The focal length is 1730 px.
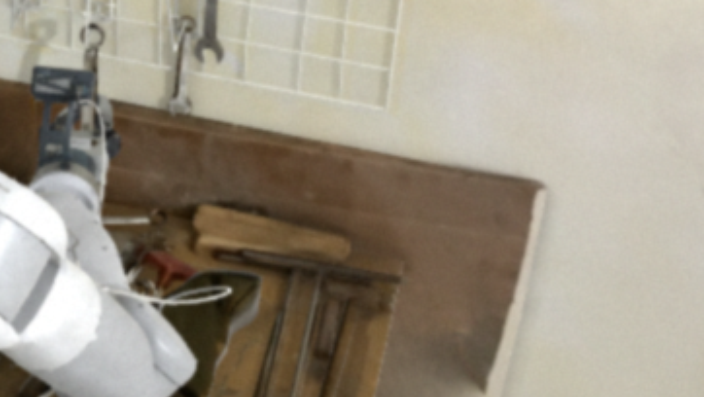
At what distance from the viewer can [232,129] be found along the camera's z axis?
7.013 feet

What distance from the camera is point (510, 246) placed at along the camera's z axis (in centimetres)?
219.0

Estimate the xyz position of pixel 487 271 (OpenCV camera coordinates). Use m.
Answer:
(0.172, 0.093, 2.225)

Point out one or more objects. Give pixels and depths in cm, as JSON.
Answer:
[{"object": "brown rod", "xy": [327, 392], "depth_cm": 202.5}, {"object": "dark wrench", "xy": [209, 39], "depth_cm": 200.2}, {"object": "light brown wooden block", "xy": [257, 232], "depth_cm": 214.7}]

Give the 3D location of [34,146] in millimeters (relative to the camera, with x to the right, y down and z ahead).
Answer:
(-409, -66, 2201)

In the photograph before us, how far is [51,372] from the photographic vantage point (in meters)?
1.409

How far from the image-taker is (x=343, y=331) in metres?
2.089

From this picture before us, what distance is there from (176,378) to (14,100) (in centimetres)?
73.0

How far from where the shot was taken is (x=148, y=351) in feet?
4.923

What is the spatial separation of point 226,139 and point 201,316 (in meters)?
0.233

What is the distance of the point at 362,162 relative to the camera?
2.134 meters

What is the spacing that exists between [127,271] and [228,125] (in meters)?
0.220

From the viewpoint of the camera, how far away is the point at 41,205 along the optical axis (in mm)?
1287

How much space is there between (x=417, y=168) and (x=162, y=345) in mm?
677

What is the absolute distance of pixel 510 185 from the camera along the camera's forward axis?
2.124 m
